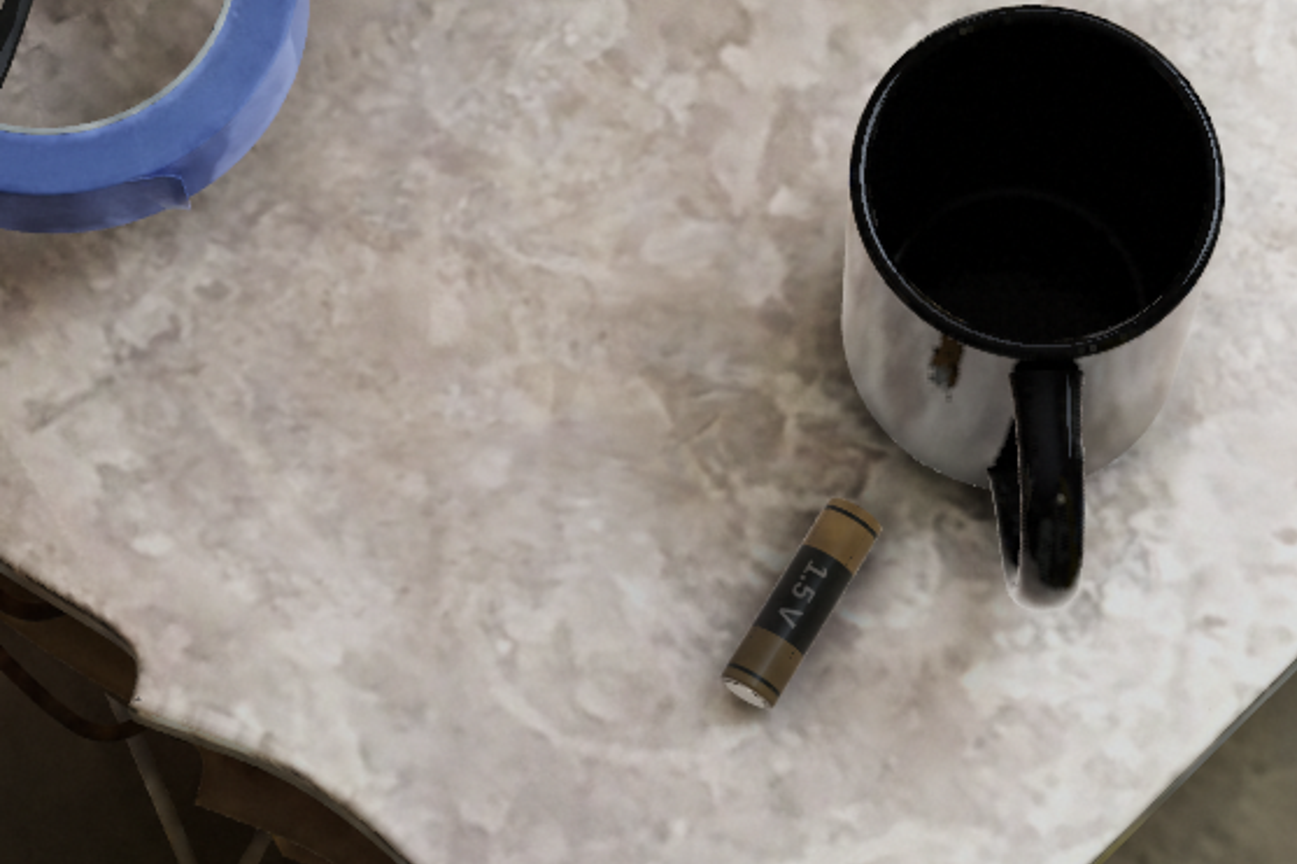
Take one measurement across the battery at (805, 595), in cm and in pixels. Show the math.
Real size ≈ 5.1 cm
Edge pixels: (742, 698), (859, 508)
Apparent size = √((859 − 742)² + (698 − 508)²) = 223 px
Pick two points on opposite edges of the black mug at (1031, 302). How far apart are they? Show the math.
Real size ≈ 7.9 cm
Edge pixels: (845, 244), (1182, 350)
Apparent size = √((1182 − 845)² + (350 − 244)²) = 353 px
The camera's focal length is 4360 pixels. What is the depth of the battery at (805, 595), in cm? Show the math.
Distance = focal length × real size / apparent size = 4360 × 5.1 / 223 = 99.7 cm
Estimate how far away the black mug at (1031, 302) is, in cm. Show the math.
Distance = focal length × real size / apparent size = 4360 × 7.9 / 353 = 97.6 cm
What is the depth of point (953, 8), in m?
1.055
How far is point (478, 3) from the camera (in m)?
1.044
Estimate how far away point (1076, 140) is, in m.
1.008
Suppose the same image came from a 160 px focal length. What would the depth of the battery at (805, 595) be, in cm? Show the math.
Distance = focal length × real size / apparent size = 160 × 5.1 / 223 = 3.7 cm
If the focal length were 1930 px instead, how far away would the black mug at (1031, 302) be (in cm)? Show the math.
Distance = focal length × real size / apparent size = 1930 × 7.9 / 353 = 43.2 cm
